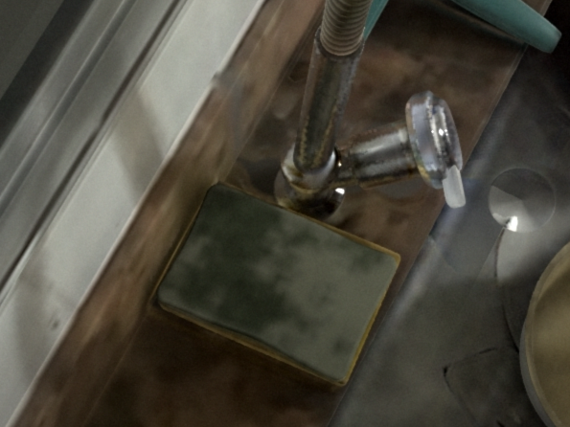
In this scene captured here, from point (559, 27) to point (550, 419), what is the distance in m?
0.30

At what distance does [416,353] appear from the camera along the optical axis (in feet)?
2.07

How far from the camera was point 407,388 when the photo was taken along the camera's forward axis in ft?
2.04

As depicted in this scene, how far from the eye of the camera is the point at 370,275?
1.527 feet

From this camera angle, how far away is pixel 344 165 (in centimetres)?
48.0

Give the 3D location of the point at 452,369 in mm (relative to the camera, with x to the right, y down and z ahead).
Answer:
(115, 107, 627)

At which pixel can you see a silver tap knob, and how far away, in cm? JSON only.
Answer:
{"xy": [445, 153], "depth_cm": 45.7}

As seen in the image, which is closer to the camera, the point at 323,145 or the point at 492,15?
the point at 323,145

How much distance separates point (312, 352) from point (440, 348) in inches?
7.92

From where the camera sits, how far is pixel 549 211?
659 mm

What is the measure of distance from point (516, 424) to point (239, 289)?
257 mm

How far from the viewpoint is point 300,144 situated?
44.1 centimetres

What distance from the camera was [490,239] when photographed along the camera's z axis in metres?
0.65

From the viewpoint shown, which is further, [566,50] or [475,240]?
[566,50]

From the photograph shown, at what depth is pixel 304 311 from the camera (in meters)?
0.46

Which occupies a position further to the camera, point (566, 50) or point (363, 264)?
point (566, 50)

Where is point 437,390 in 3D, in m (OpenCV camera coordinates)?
(0.104, 0.121, 0.623)

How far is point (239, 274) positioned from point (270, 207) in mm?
39
